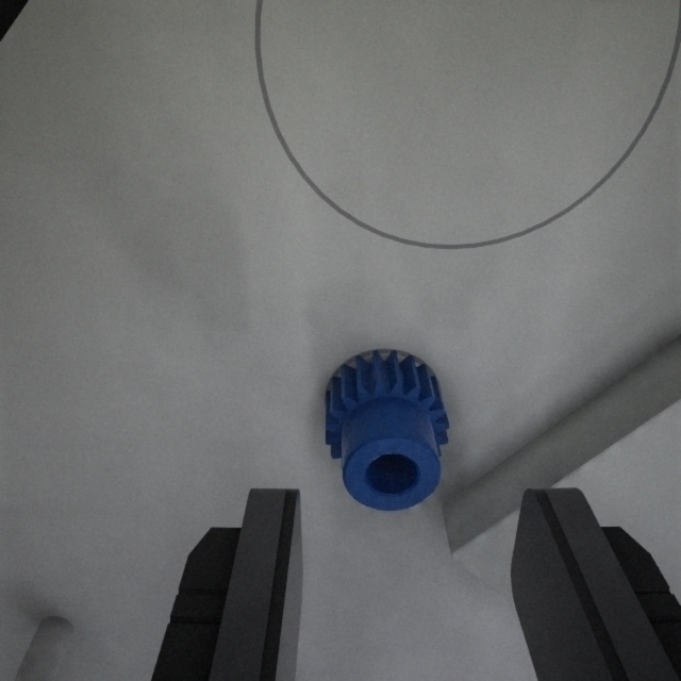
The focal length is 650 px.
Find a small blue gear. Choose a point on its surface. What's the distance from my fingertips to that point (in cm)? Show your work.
Where the fingertips would meet: pixel (413, 566), depth ≈ 9.1 cm
Small blue gear: pixel (362, 428), depth ≈ 10.5 cm
Forward = object depth - fingertip depth = 10.5 - 9.1 = 1.4 cm
Right of the fingertips ≈ -0.7 cm
Down from the fingertips ≈ -1.8 cm
Total distance = √(forward² + right² + down²) = √(1.4² + (-0.7)² + (-1.8)²) = 2.4 cm
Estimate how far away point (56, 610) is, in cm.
15.1
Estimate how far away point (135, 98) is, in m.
0.098
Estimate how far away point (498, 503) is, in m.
0.124
